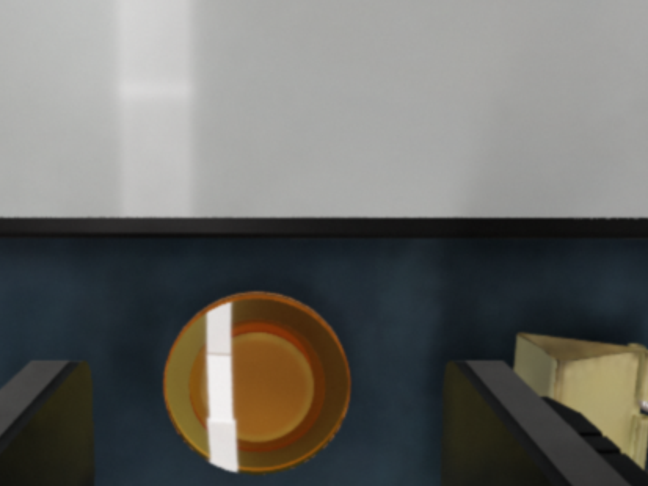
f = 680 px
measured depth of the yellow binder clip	10.2 cm.
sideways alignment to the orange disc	Left: 0.3 cm.
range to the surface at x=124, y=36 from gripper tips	6.3 cm.
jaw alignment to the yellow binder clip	Right: 4.8 cm / up: 0.5 cm.
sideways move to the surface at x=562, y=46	Right: 4.5 cm.
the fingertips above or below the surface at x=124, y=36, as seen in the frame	Below.
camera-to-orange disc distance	10.8 cm.
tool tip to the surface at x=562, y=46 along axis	2.1 cm.
